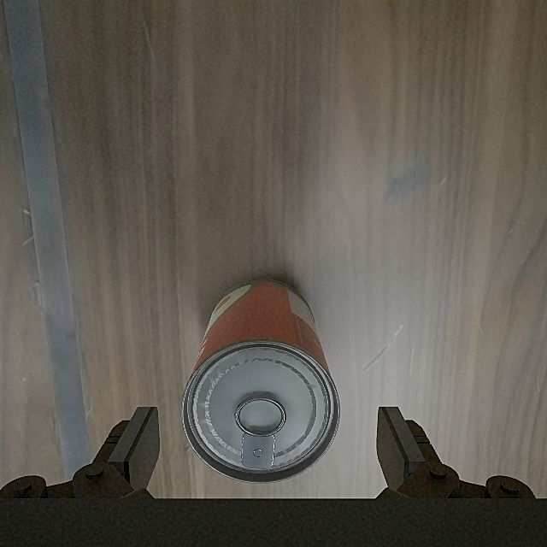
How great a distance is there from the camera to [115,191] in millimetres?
274

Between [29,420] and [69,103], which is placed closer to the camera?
[69,103]

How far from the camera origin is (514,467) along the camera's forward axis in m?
0.322

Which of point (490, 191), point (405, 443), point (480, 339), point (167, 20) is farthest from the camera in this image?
point (480, 339)

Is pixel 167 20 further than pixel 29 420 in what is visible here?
No

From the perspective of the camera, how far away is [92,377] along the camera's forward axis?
0.301 meters

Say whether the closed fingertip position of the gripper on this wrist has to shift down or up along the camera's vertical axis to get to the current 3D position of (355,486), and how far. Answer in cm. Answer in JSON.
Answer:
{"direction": "down", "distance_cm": 8.6}

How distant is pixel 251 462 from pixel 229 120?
0.179 metres

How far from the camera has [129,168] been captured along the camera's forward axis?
0.891ft

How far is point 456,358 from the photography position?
11.91 inches

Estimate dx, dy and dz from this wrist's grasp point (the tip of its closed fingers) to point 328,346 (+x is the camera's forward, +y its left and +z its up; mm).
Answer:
(107, -37, 13)

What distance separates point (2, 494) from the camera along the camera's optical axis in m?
0.131

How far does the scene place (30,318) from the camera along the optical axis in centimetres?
29.1

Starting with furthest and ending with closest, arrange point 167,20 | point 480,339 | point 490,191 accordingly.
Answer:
1. point 480,339
2. point 490,191
3. point 167,20

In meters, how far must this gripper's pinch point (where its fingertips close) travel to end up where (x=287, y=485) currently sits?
0.155

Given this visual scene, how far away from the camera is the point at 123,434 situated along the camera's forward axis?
0.161 meters

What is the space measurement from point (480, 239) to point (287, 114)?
0.448 feet

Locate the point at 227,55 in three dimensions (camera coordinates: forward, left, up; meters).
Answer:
(0.259, 0.025, 0.118)

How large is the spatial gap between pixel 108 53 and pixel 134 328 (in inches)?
6.20

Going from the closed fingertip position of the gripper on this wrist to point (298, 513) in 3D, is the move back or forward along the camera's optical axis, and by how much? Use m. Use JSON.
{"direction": "back", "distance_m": 0.158}

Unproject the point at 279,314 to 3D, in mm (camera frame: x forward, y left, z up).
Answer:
(226, -3, -19)

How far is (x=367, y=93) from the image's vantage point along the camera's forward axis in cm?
26.5

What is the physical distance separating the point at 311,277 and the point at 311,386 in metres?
0.101

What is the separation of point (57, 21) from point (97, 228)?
0.365 feet

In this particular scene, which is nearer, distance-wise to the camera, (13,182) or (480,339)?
(13,182)

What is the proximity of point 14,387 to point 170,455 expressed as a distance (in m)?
0.108

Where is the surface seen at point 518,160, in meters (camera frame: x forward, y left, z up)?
(0.275, -0.141, 0.065)
